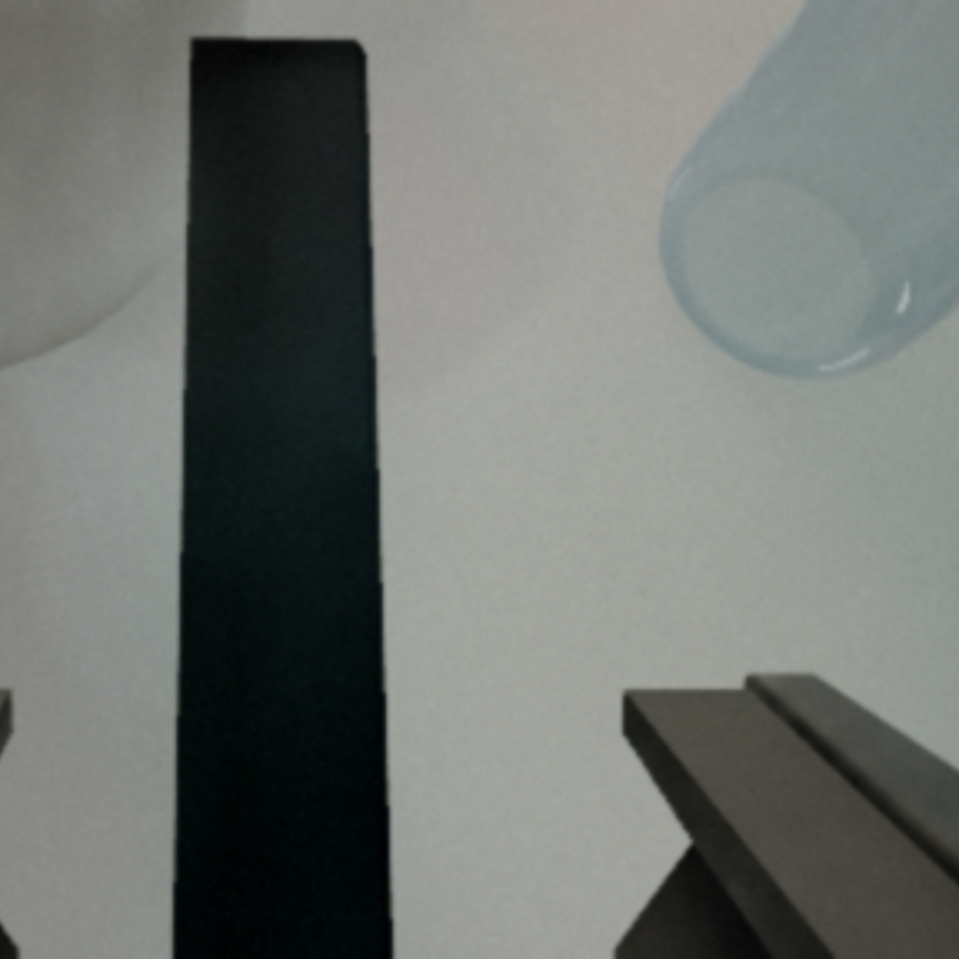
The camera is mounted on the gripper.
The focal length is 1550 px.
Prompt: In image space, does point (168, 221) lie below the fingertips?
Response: no

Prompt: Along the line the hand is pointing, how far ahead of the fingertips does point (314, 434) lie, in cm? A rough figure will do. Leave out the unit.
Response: 1

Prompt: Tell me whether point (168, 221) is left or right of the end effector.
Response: left

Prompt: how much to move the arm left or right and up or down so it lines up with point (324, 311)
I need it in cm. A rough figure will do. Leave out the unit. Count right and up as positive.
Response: 0, 3

